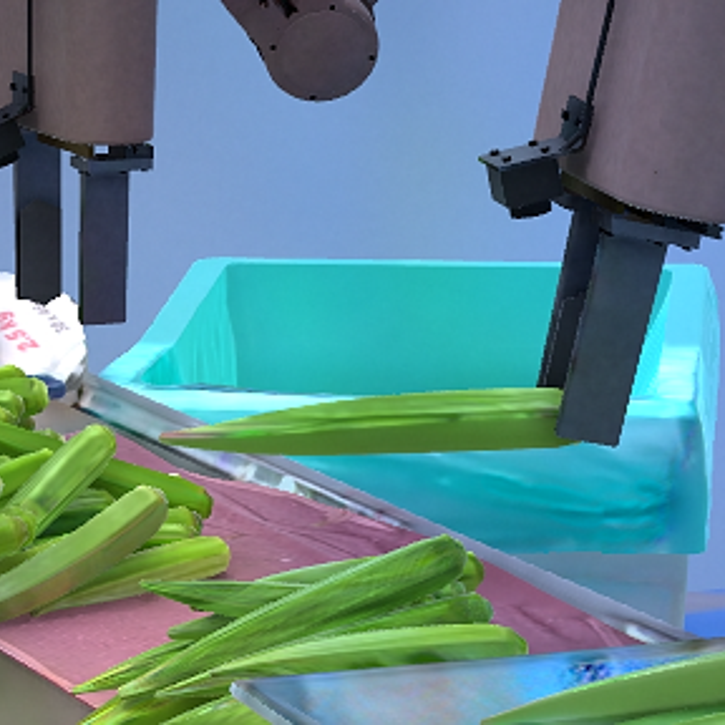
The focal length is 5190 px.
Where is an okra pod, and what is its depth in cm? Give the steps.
Pixel: (434, 429)
Endpoints: (171, 432), (558, 417)
Size in the image = √((558 − 171)² + (432 − 417)²) = 387 px
True size ≈ 15.5 cm
Distance from the camera = focal length × true size ÷ size in the image = 5190 × 15.5 ÷ 387 = 207.9 cm
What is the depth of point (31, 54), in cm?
277.2
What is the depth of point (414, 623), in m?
2.30
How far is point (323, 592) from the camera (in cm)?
228.9
